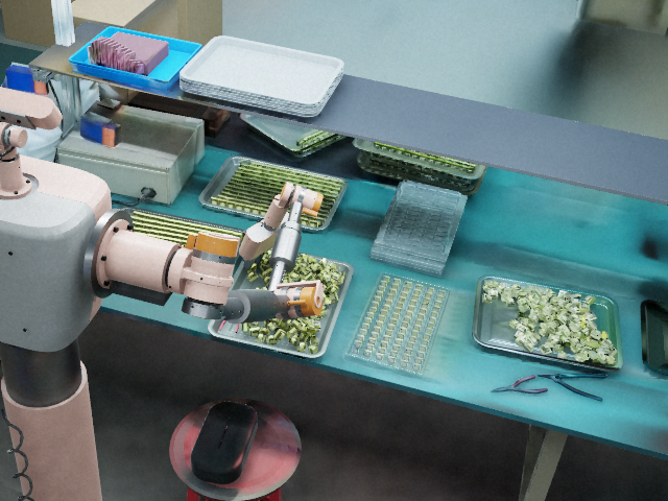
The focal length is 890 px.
1. What's the distance between the spot at (212, 364) and the black rounded box at (238, 429)? Give it in feet. Just the number.
3.0
2. Please tell me the depth of the black rounded box at (238, 429) as seen from the camera. Give it in feet. Just the number.
7.4
3. At what distance from the camera does the spot at (409, 163) appear? Give it in feet. Just the number.
9.1
